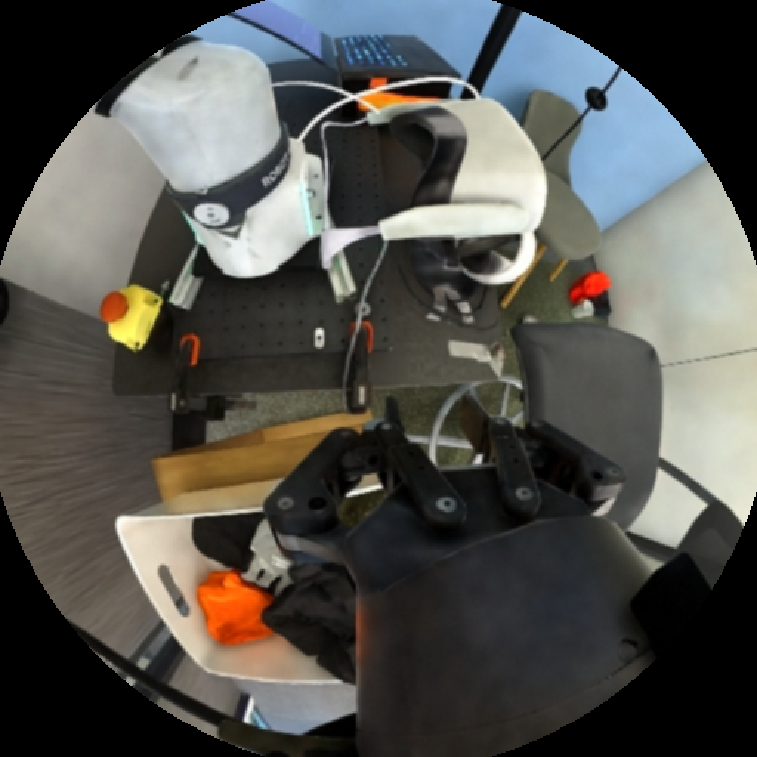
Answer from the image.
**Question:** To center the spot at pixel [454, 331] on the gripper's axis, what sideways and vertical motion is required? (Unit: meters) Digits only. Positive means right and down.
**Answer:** 0.070, -0.019

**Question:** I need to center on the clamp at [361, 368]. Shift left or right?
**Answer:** left

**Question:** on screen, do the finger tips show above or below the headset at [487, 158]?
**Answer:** below

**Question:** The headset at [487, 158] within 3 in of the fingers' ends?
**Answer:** no

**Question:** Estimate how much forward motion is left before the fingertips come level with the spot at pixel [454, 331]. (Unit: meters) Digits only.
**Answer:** 0.194

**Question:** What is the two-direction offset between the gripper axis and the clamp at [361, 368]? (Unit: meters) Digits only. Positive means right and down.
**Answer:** -0.049, 0.011

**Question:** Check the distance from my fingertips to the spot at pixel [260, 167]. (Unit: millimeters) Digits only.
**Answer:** 225

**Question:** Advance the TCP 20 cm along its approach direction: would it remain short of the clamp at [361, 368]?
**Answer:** no

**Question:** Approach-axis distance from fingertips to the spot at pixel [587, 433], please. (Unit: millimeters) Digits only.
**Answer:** 156

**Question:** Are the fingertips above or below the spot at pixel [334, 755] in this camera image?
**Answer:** above

